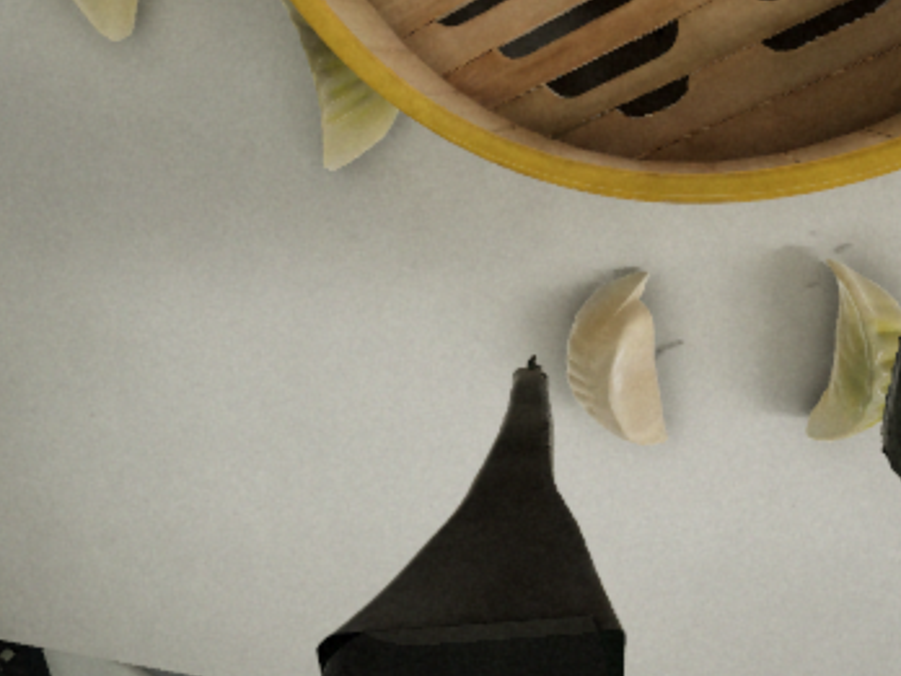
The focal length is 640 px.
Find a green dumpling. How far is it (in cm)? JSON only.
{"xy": [855, 345], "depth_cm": 17.5}
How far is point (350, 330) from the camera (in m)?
0.24
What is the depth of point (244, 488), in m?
0.28
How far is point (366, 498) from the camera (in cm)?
26.0
